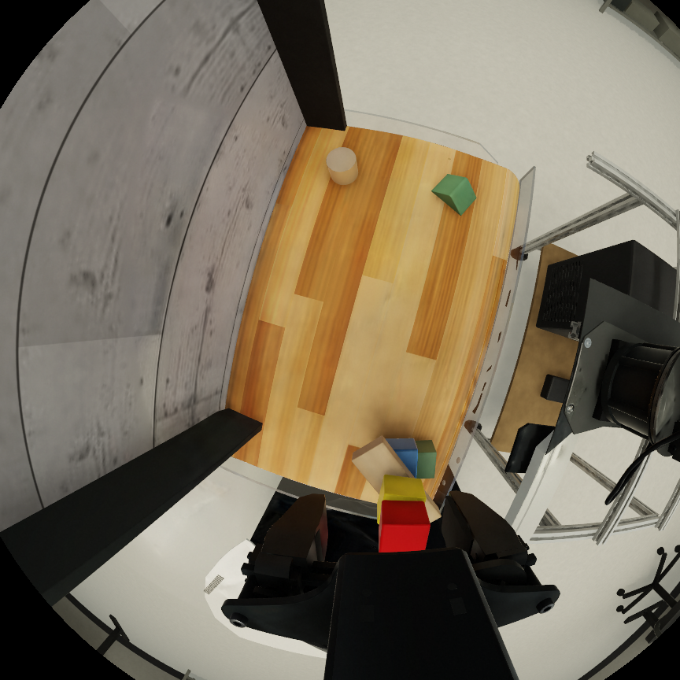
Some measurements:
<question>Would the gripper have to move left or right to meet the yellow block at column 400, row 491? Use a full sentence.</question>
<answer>To center on the yellow block at column 400, row 491, the arm must translate right.</answer>
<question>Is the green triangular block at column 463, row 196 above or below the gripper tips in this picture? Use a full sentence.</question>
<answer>In the picture, the green triangular block at column 463, row 196 is above the gripper tips.</answer>
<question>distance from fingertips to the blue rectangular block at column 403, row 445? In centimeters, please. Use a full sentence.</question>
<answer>From the fingertips, the distance to the blue rectangular block at column 403, row 445 comes to 11.9 cm.</answer>
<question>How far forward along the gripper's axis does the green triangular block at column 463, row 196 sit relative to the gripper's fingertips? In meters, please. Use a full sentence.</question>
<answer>For the fingertips to be even with the green triangular block at column 463, row 196, the arm must advance 0.148 m.</answer>
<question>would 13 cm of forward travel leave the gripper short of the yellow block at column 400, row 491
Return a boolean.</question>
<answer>False</answer>
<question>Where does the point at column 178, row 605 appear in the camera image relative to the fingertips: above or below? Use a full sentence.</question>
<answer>The point at column 178, row 605 appears below the fingertips in the camera image.</answer>
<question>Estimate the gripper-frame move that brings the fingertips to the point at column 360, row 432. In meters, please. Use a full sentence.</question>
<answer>In the end effector's own frame, reaching the point at column 360, row 432 takes a move of 0.017 m to the left, 0.025 m down and 0.167 m forward.</answer>
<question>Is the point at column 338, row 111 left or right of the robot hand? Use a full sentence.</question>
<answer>With respect to the fingers, the point at column 338, row 111 is located on the left.</answer>
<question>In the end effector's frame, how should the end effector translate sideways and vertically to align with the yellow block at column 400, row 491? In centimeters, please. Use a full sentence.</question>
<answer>The in-plane displacement from the gripper axis to the yellow block at column 400, row 491 amounts to 1.5 cm to the right and 3.3 cm down.</answer>
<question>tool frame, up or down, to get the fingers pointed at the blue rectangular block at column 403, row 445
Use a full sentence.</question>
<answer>In the end effector's frame, the vertical direction toward the blue rectangular block at column 403, row 445 is down.</answer>
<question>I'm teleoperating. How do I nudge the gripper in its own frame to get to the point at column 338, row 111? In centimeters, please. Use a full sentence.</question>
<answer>Measured from the fingertips in the gripper frame, the point at column 338, row 111 lies 3.8 cm to the left, 29.3 cm up and 12.7 cm forward.</answer>
